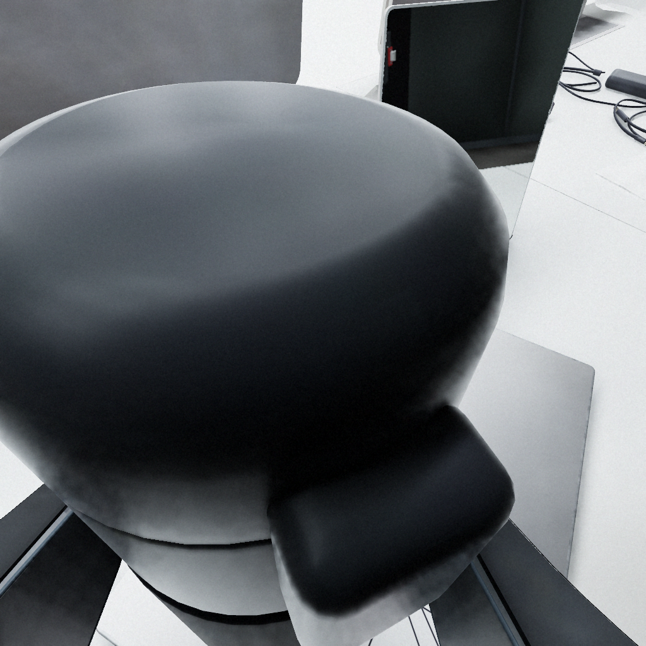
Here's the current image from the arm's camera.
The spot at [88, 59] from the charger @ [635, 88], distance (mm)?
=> about 907mm
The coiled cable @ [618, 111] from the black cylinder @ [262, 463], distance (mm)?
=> about 954mm
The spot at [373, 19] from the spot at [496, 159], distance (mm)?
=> about 844mm
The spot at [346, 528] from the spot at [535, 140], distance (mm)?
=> about 490mm
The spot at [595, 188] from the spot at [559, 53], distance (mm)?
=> about 278mm
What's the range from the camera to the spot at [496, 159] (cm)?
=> about 42.4cm
